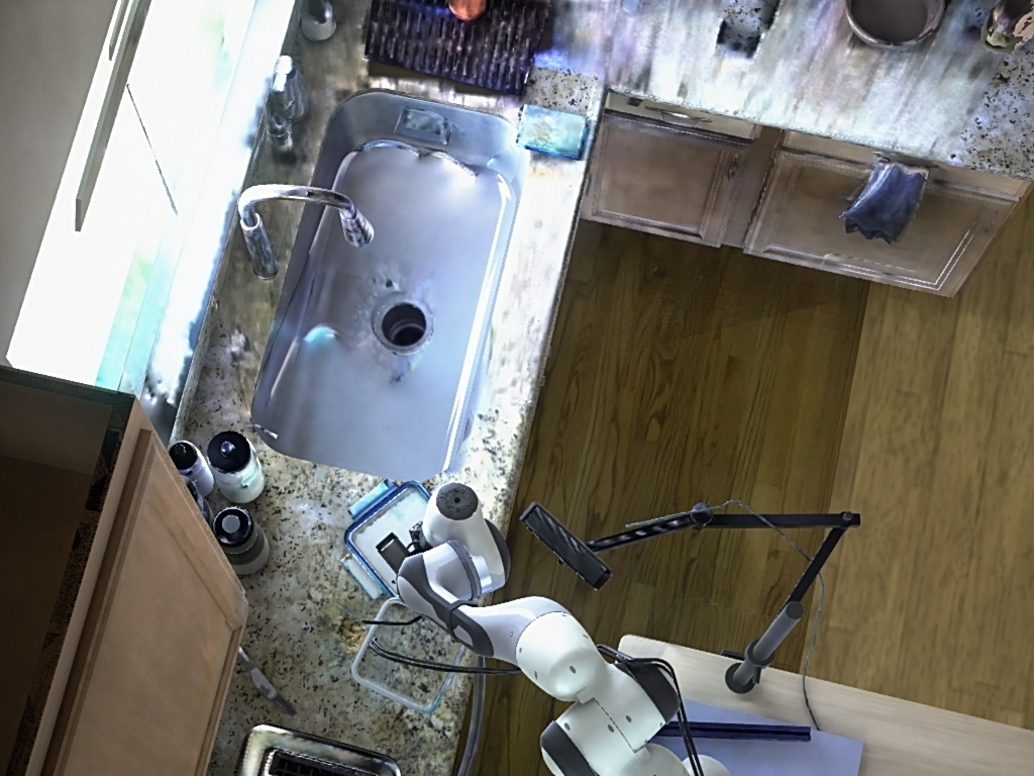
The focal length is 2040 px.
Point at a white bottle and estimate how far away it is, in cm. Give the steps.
Pixel: (250, 481)
Edge pixels: (218, 485), (261, 465)
Size in pixels = √((261 - 218)² + (485 - 465)²) = 47 px
True size ≈ 8.3 cm
Distance = focal length × true size / size in pixels = 2040 × 8.3 / 47 = 360.3 cm
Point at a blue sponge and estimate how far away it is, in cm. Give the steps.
Pixel: (537, 125)
Edge pixels: (520, 125), (585, 139)
Size in pixels = √((585 - 520)² + (139 - 125)²) = 66 px
True size ≈ 12.6 cm
Distance = focal length × true size / size in pixels = 2040 × 12.6 / 66 = 389.5 cm
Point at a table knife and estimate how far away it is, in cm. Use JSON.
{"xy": [268, 689], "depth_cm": 354.5}
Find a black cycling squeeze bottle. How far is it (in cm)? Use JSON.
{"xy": [250, 552], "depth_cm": 349.6}
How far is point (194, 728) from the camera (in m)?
2.869
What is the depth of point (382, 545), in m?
3.344
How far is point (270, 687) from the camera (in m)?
3.546
